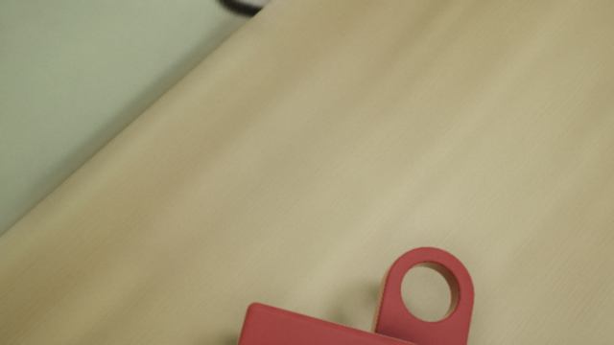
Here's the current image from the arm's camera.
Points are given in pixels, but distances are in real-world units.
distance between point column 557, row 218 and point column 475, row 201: 2.3 centimetres
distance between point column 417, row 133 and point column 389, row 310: 6.5 centimetres
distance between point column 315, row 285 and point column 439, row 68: 7.2 centimetres
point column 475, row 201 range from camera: 19.3 centimetres
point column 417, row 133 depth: 19.7 centimetres
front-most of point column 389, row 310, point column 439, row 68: Point column 389, row 310
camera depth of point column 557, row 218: 19.4 centimetres
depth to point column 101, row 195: 18.3 centimetres
